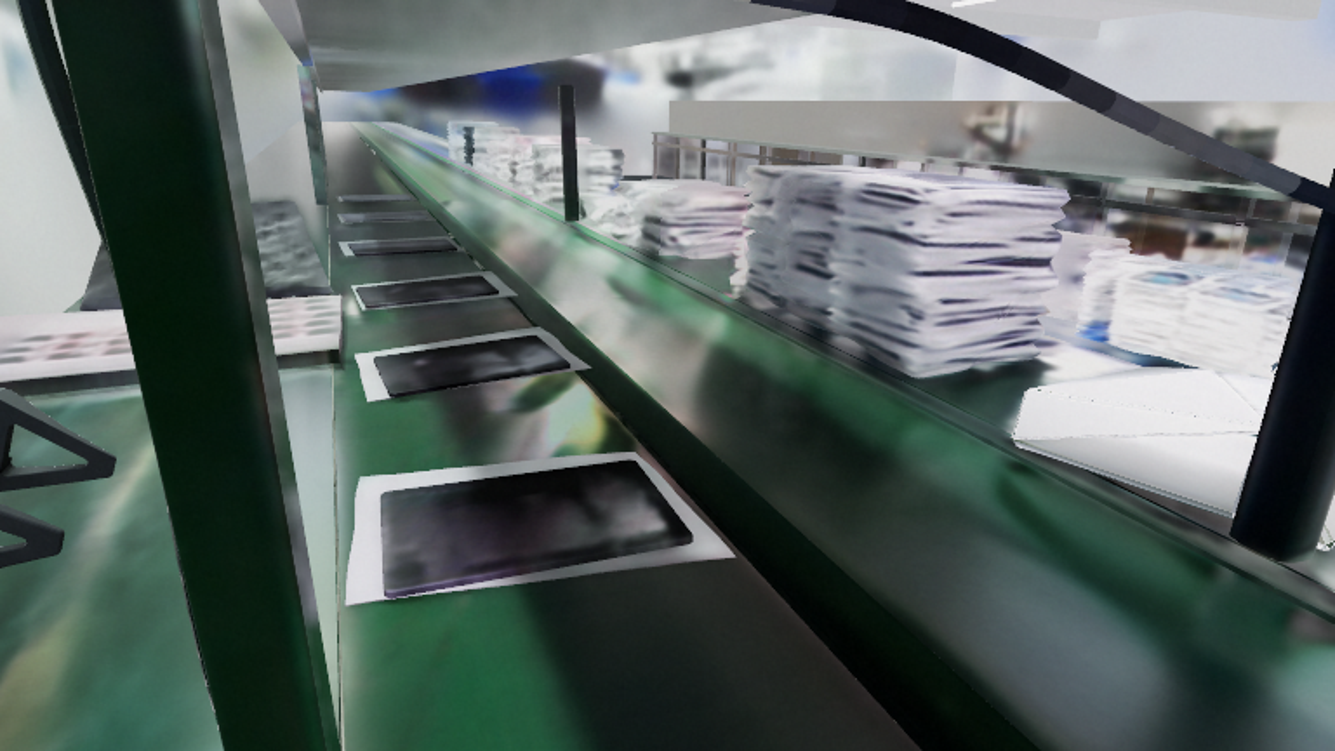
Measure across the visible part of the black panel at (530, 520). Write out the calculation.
Real size ≈ 23.2 cm
Edges: (382, 545), (665, 498)
Size in pixels = √((665 - 382)² + (545 - 498)²) = 287 px
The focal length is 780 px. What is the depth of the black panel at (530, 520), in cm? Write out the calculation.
Depth = focal length · real size / size in pixels = 780 · 23.2 / 287 = 63.1 cm
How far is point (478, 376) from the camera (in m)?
0.957
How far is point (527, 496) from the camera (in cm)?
67.5
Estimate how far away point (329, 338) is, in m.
1.047
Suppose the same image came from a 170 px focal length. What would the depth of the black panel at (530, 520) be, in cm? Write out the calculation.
Depth = focal length · real size / size in pixels = 170 · 23.2 / 287 = 13.7 cm
